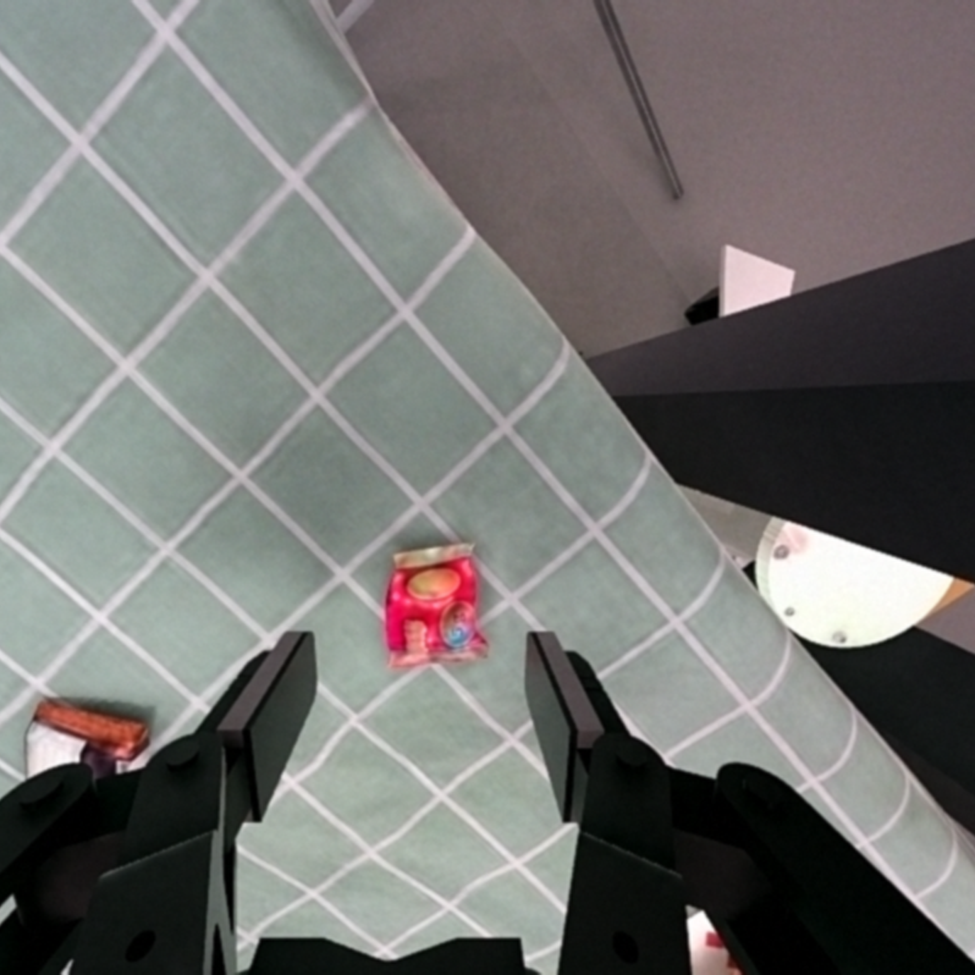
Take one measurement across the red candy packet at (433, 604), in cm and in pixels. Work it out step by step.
Physical span ≈ 3.1 cm
Edges: (386, 609), (475, 600)
Apparent span = √((475 − 386)² + (609 − 600)²) = 89 px
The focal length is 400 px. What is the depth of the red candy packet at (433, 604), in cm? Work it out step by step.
Depth = focal length × physical span ÷ apparent span = 400 × 3.1 ÷ 89 = 13.9 cm
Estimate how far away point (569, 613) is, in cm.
14.5
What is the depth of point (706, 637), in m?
0.146
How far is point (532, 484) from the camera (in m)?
0.135
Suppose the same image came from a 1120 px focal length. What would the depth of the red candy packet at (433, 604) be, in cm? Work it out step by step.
Depth = focal length × physical span ÷ apparent span = 1120 × 3.1 ÷ 89 = 39.0 cm
